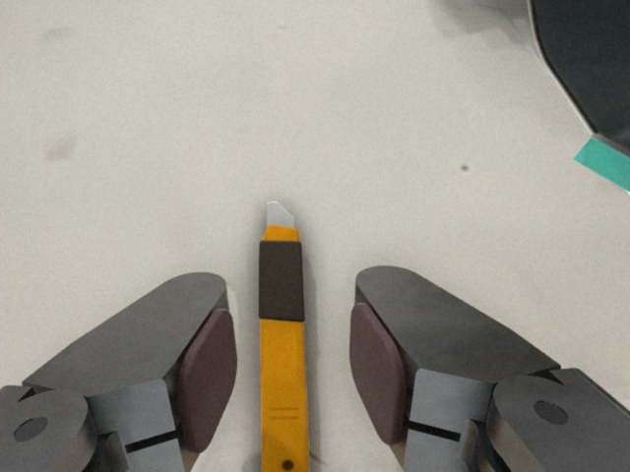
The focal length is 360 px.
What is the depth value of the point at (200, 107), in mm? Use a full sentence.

Measured from the camera, the point at (200, 107) is 186 mm away.

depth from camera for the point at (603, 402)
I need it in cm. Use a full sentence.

The point at (603, 402) appears at a camera distance of 6.6 cm.

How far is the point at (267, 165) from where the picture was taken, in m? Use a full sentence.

The distance from the camera to the point at (267, 165) is 0.178 m.

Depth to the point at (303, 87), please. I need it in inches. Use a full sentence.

The camera sees the point at (303, 87) at a depth of 7.6 in.

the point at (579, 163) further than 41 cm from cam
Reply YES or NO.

NO

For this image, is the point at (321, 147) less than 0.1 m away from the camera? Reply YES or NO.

NO

